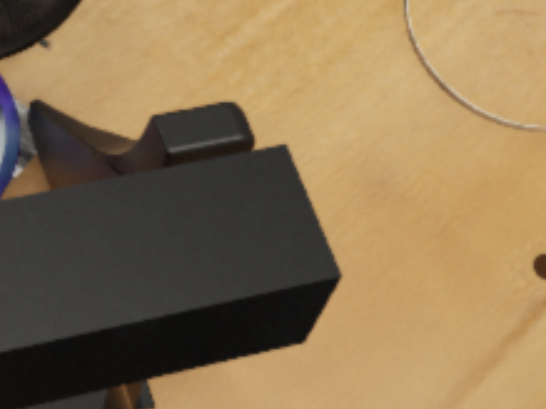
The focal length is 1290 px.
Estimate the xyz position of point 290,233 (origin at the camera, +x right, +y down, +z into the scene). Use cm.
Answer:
(0.3, 0.4, 20.5)

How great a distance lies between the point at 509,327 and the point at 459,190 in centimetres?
4.5

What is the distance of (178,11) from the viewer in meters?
0.411

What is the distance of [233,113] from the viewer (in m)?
0.274

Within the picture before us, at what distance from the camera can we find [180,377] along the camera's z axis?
0.364m

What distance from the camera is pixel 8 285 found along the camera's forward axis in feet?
0.622

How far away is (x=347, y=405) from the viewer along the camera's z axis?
374 mm

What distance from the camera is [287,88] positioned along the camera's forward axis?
41.0 cm

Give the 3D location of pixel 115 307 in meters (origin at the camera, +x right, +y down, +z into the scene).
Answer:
(-0.023, 0.016, 0.192)

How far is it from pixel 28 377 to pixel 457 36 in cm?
27.0

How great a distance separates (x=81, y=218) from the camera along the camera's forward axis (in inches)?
7.80

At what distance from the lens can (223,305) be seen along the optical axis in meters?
0.197

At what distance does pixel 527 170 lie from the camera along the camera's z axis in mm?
421

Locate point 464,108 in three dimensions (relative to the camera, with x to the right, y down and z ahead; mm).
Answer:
(61, -31, 424)
